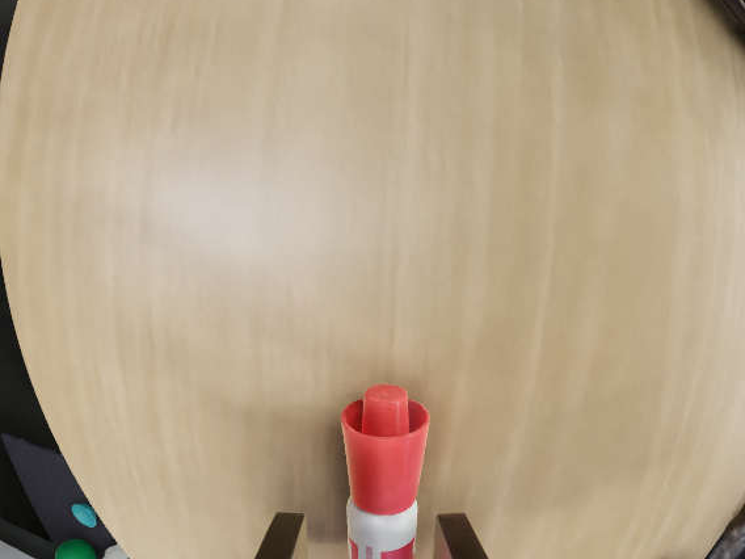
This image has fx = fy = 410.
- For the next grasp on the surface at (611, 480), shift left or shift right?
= right
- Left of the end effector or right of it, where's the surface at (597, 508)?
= right
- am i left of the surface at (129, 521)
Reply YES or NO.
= NO
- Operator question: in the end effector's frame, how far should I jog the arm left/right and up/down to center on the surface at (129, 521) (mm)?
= 78 to the left; 13 down
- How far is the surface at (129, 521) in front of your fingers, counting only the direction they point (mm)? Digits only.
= 15
